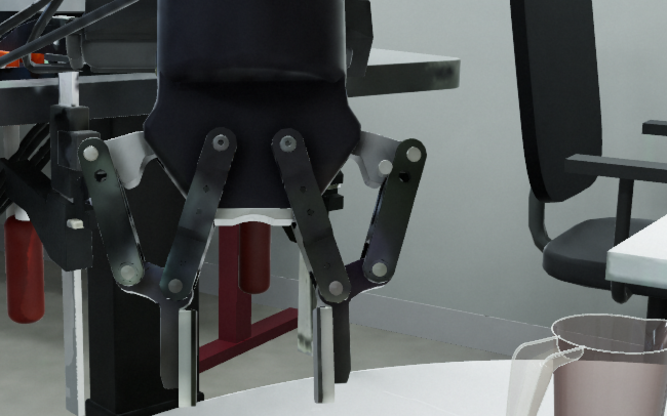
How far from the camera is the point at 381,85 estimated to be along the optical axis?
0.983 m

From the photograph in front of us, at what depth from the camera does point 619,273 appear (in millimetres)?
1335

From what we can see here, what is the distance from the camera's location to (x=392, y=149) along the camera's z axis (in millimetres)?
471

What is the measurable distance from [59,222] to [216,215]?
0.362m

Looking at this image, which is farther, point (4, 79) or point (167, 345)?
point (4, 79)

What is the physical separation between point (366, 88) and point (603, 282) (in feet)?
4.858

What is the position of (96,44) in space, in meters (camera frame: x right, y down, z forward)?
(-0.107, -0.074, 0.543)

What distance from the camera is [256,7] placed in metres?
0.443

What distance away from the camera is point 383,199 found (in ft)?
1.522

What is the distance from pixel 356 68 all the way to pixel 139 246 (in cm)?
15.5

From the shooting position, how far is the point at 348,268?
1.523 ft

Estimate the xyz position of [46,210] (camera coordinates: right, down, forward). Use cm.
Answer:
(-19.2, 0.2, 80.4)

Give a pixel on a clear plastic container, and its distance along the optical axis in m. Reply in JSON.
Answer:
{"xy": [626, 355], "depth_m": 0.748}

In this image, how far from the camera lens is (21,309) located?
85.4 centimetres

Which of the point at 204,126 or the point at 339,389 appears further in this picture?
the point at 339,389

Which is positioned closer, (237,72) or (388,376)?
(237,72)

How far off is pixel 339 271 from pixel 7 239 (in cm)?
45.1

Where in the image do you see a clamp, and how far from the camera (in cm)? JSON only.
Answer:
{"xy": [60, 231], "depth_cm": 79.4}

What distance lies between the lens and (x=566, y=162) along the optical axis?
88.46 inches
